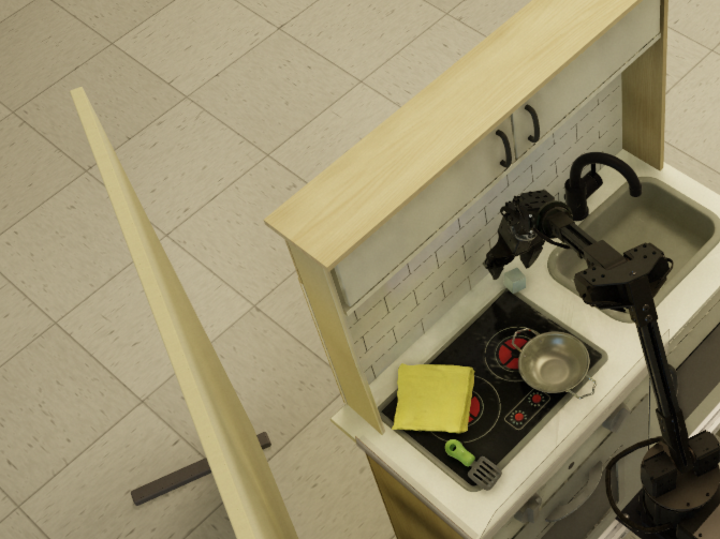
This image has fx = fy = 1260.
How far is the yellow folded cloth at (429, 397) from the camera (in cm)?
176.1
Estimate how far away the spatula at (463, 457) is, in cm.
169.3
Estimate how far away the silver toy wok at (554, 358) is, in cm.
180.9
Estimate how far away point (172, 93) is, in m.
3.10
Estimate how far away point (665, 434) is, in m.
1.51
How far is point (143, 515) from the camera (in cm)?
241.7
